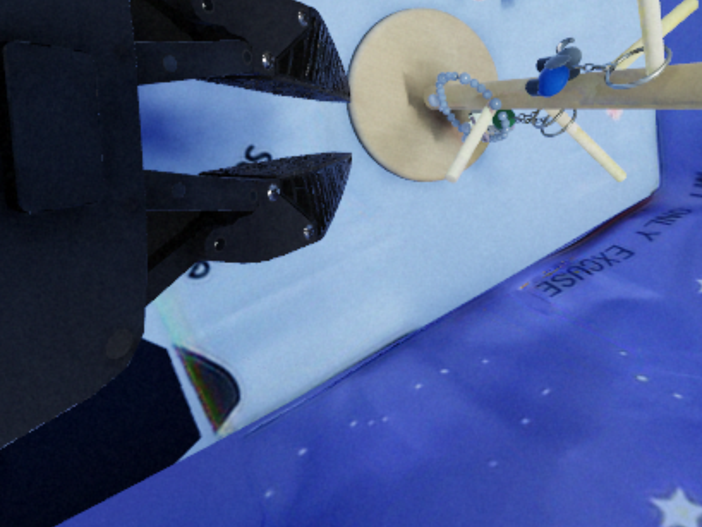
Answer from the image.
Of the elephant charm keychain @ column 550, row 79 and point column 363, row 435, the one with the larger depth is point column 363, row 435.
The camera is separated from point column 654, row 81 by 153 mm.
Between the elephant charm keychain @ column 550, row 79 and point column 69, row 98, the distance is 199 mm.
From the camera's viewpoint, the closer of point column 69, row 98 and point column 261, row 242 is point column 69, row 98.
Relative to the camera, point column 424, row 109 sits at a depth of 351 mm.
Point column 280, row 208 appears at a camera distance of 146 mm.
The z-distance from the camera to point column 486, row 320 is 400 mm.
